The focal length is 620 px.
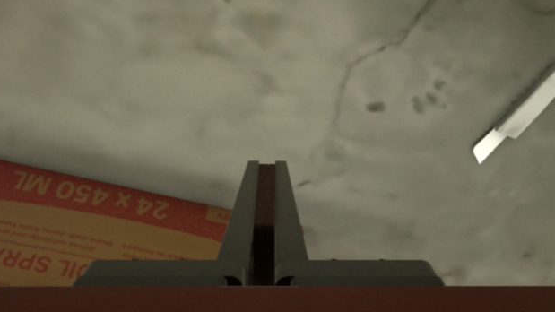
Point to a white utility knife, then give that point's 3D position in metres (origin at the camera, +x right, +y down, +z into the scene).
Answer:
(542, 87), at (0.229, -0.059, 0.534)

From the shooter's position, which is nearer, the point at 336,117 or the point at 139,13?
the point at 139,13

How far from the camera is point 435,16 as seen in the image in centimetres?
51.0

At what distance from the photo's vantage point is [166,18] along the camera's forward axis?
51.9 centimetres

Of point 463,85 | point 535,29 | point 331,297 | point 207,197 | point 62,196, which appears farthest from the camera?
point 207,197

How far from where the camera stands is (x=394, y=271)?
0.097 meters

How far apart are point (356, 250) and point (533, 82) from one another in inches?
10.07

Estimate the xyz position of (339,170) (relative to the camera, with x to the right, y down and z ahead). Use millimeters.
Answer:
(61, 15, 611)

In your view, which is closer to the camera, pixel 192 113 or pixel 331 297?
pixel 331 297

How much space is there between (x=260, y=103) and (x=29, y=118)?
0.222m

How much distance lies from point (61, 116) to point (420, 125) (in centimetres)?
33.7

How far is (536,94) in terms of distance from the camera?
0.538m

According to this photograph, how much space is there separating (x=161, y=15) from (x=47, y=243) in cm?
22.4

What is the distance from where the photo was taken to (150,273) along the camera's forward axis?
96 mm

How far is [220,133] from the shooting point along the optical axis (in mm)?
588

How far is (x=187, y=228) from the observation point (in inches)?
23.86

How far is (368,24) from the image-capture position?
1.693 ft

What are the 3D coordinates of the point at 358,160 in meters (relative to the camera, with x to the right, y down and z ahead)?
(0.079, 0.004, 0.602)
